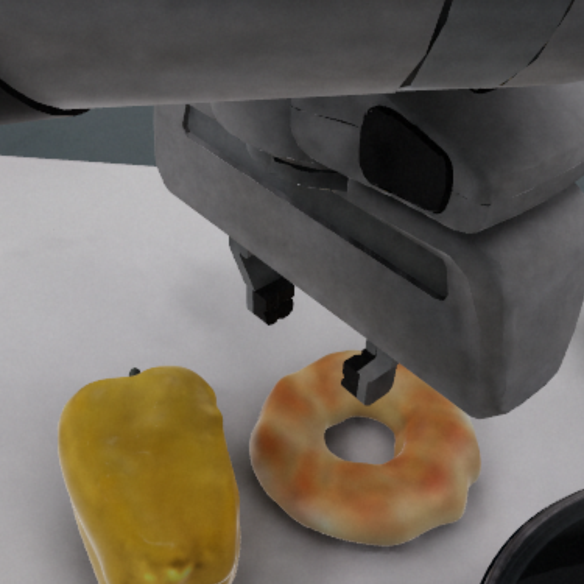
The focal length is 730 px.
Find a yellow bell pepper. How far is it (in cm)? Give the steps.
Location: (179, 527)
Opposite edges: (74, 517), (233, 471)
Size in pixels = sqrt((233 - 74)^2 + (517 - 471)^2) = 166 px
True size: about 6.4 cm
Depth = focal length * true size / size in pixels = 730 * 6.4 / 166 = 28.1 cm
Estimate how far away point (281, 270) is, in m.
0.30
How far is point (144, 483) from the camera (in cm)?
27.9
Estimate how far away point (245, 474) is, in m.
0.35
